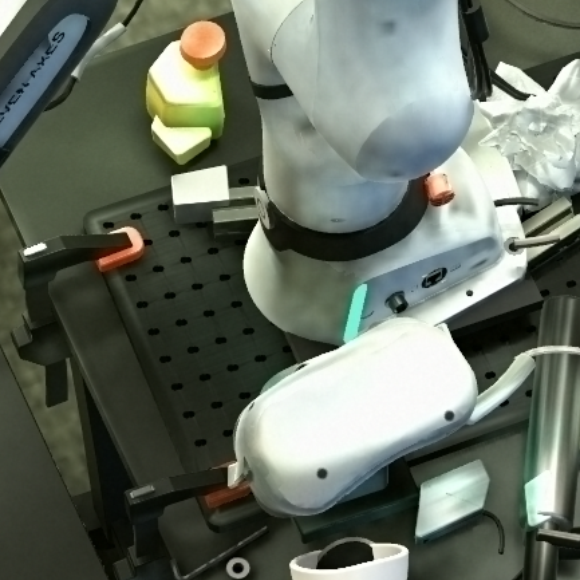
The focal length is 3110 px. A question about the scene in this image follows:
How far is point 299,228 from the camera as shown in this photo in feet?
7.60

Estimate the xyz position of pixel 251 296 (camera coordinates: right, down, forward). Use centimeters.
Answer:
(-3.1, 0.5, 244.7)

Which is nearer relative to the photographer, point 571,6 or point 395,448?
point 395,448

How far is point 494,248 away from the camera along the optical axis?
2432 millimetres

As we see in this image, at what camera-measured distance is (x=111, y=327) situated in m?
2.49

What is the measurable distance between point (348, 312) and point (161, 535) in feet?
0.74

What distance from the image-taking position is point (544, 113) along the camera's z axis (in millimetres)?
2501

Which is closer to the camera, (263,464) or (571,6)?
(263,464)

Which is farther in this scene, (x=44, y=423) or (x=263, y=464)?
(x=44, y=423)

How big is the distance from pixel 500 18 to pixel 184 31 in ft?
0.97

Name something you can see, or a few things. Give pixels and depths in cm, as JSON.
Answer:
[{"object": "vr headset", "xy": [369, 414], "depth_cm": 220.5}]

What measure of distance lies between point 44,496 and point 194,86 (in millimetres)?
353

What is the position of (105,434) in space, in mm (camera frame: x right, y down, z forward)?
(-177, 139, 2991)

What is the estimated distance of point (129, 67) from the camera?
2.62m

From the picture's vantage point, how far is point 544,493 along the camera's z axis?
237.5 cm

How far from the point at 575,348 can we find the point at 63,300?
0.45 m

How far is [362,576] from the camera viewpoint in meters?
2.19

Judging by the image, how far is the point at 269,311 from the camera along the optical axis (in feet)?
7.98
